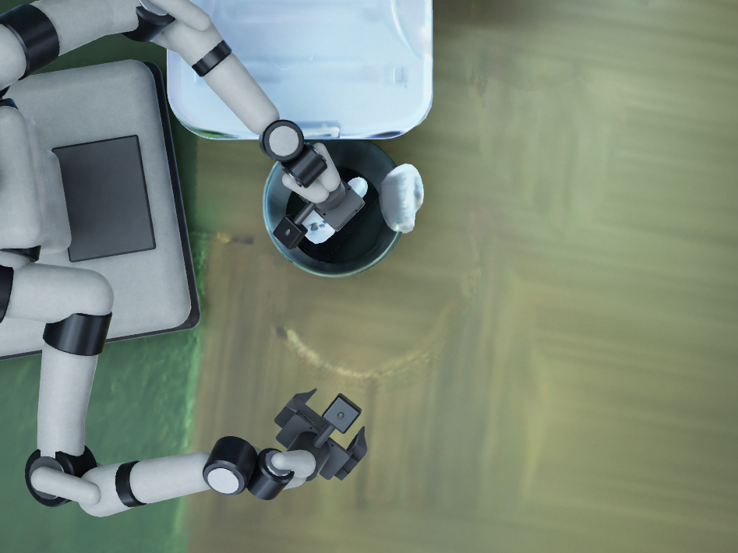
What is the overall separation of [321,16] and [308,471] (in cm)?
75.6

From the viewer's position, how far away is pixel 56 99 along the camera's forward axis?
2347 millimetres

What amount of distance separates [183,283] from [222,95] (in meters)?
0.440

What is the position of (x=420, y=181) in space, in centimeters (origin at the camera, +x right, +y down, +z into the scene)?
(8.6, -16.0, 228.9)

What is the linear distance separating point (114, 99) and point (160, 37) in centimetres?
33.9

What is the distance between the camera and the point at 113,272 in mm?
2342

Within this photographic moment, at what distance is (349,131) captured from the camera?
2.218 meters

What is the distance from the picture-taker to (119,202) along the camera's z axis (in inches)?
92.07

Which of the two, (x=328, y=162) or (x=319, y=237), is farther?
(x=319, y=237)

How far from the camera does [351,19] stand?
2.221 metres

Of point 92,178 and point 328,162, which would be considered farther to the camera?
point 92,178

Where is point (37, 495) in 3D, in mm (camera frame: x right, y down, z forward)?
(-482, 318, 1980)

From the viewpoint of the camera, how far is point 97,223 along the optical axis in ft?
7.666

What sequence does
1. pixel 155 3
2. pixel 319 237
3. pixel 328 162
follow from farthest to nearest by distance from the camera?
pixel 319 237 > pixel 328 162 > pixel 155 3

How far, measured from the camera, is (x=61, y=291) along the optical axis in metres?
1.905

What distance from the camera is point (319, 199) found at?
2.146 meters

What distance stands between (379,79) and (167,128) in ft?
1.465

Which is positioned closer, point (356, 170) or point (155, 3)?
point (155, 3)

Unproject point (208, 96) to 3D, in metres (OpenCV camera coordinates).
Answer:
(-0.260, -0.291, 2.212)

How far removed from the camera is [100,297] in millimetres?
1928

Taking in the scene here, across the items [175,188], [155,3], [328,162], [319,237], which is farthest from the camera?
[175,188]

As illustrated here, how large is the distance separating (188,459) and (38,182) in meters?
0.438

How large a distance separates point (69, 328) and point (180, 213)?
560 mm
